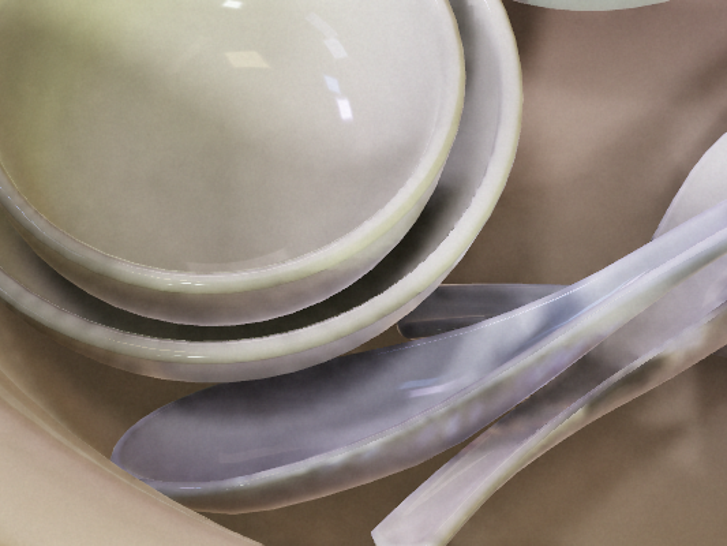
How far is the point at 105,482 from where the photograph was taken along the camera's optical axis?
0.24 meters

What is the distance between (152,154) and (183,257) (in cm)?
2.2

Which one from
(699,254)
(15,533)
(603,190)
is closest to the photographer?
(15,533)

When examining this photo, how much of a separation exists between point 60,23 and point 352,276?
0.07 meters

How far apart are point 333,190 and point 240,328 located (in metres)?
0.03

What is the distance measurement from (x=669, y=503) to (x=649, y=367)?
0.115 feet

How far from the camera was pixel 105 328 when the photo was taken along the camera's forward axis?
1.024 ft

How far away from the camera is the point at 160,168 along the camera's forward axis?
0.35 m

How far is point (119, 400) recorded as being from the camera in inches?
13.75

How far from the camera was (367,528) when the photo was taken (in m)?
0.34

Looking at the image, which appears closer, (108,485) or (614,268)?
(108,485)

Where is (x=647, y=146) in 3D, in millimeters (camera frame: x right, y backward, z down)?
(51, -378, -23)

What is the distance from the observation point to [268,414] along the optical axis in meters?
0.33

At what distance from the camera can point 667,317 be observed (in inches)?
13.55

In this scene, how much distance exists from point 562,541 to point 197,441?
0.06m

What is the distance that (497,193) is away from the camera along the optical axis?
0.33m

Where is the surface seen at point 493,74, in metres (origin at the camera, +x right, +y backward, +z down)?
(0.021, -0.340, -0.032)

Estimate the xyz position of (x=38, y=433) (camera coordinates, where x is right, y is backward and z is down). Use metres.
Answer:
(-0.038, -0.243, 0.019)

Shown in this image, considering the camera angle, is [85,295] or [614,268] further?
[85,295]

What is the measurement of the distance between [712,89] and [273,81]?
83 millimetres

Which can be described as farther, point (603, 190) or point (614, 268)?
point (603, 190)

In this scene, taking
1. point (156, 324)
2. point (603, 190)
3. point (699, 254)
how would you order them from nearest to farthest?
point (699, 254) → point (156, 324) → point (603, 190)

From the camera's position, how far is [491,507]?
344 mm
